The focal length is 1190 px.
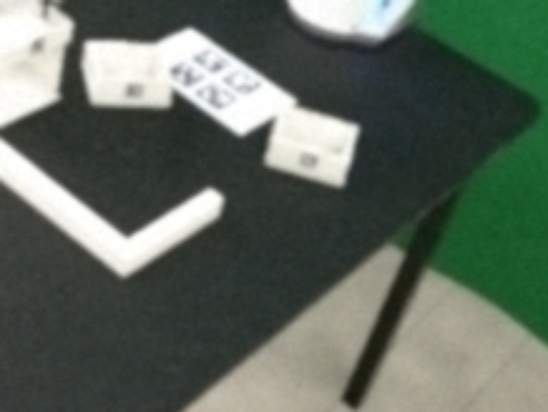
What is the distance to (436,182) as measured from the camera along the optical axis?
164.5cm

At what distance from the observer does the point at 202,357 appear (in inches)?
51.26

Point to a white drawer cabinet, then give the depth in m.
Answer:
(23, 71), 1.555 m

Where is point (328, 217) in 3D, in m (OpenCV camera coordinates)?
(0.069, 0.014, 1.532)

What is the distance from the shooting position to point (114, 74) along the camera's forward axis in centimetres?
164.2

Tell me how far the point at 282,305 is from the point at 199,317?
106 mm

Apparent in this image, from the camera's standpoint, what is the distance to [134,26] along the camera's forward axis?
174.7cm

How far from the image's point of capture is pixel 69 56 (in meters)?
1.652

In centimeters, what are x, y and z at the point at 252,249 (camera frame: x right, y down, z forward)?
(-2.6, 5.3, 145.1)

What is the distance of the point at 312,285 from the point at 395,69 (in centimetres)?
52.4

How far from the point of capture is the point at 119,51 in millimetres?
1633

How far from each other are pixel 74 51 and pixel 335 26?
40.0 centimetres

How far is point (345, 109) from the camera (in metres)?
1.721

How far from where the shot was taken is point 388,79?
1.808 metres
